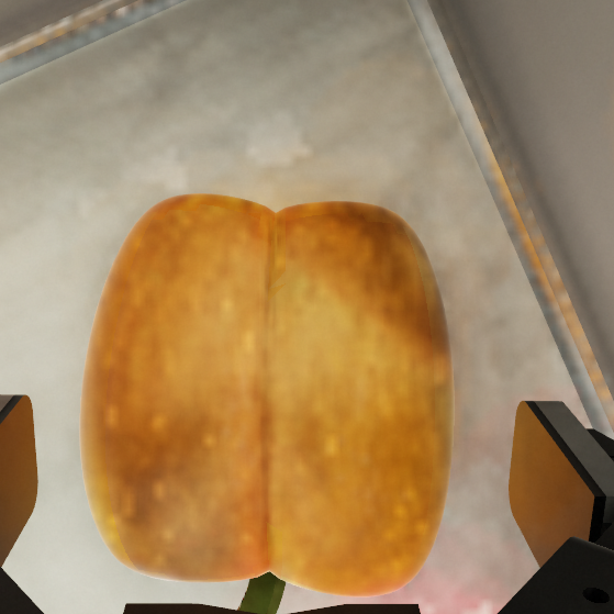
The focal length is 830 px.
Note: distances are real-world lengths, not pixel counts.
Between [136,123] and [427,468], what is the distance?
112 millimetres

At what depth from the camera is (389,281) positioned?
5.77 inches

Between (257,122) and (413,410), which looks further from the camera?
(257,122)

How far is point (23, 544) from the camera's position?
21.0 cm

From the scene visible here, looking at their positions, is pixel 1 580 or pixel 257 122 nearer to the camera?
pixel 1 580

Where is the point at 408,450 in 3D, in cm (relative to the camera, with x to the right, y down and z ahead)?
(1.8, 2.5, 14.5)

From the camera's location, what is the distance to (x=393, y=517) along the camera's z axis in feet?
0.479

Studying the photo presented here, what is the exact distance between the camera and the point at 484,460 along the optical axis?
213mm

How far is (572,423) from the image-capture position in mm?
133

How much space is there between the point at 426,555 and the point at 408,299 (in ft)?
0.165

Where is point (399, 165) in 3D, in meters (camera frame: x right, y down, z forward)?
(0.023, -0.035, 0.207)

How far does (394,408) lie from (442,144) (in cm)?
8.8

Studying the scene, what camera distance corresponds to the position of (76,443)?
20.9cm

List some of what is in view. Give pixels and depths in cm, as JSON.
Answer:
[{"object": "orange bell pepper", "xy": [256, 316], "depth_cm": 14.3}]

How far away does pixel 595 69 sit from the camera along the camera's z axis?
14.4 centimetres

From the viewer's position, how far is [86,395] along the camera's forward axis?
0.153m

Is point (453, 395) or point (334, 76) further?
point (334, 76)

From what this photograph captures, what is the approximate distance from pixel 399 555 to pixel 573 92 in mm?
92
